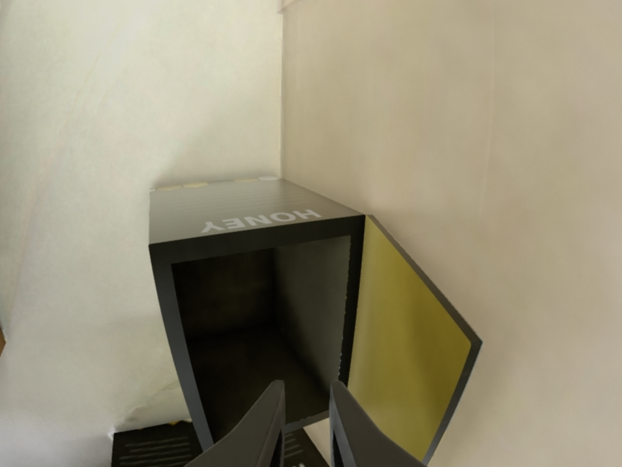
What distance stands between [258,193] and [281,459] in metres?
0.150

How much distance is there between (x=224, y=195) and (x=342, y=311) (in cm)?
9.6

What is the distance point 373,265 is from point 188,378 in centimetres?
10.4

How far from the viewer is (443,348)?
0.077 m

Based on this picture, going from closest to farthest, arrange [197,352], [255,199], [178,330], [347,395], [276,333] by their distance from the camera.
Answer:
1. [347,395]
2. [178,330]
3. [255,199]
4. [197,352]
5. [276,333]

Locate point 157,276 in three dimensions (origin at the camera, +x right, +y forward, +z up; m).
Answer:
(-0.061, 0.120, -0.017)

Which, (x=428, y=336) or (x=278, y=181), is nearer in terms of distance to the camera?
(x=428, y=336)

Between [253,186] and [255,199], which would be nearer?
[255,199]

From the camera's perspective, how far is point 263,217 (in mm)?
148

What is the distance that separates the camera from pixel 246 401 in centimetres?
20.0

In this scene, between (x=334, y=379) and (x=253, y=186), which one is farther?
(x=253, y=186)

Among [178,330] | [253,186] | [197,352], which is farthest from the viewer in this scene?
[197,352]

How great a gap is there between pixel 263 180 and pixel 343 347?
0.428 ft

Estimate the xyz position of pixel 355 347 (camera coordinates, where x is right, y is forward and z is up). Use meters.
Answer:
(0.026, 0.180, -0.066)

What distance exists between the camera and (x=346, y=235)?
161 millimetres

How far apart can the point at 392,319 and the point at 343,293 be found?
0.055 metres

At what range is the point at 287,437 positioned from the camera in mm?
282

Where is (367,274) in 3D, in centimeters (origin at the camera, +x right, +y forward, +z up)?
(2.7, 15.5, -2.0)

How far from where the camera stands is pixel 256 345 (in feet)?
0.853

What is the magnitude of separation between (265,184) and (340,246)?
0.081 m

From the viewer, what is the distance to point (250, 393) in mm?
208

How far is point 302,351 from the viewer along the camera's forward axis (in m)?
0.239

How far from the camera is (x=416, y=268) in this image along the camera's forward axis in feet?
0.329
